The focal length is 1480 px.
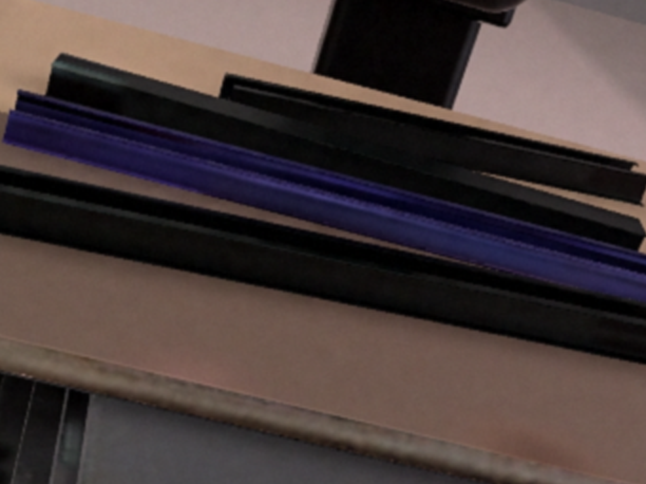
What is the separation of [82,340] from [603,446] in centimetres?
25.1

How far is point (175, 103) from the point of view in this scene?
37.66 inches

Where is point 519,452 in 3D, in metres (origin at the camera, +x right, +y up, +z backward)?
(0.089, -0.095, -0.672)

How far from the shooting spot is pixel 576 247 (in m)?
0.94

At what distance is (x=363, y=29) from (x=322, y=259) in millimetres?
788

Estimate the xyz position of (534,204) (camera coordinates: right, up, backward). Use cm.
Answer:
(13.6, 2.4, -96.9)

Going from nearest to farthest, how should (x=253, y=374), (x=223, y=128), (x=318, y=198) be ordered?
(x=253, y=374)
(x=318, y=198)
(x=223, y=128)

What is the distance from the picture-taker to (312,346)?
2.341 feet

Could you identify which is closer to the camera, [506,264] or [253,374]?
[253,374]

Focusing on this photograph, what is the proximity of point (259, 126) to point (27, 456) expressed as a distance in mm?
362

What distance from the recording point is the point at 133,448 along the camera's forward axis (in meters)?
0.61

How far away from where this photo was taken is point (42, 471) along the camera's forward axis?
63.9 centimetres

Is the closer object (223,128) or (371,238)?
(371,238)

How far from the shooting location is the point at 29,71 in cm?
100.0

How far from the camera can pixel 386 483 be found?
0.65m

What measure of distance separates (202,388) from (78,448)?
2.35 inches

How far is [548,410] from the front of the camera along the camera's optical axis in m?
0.72
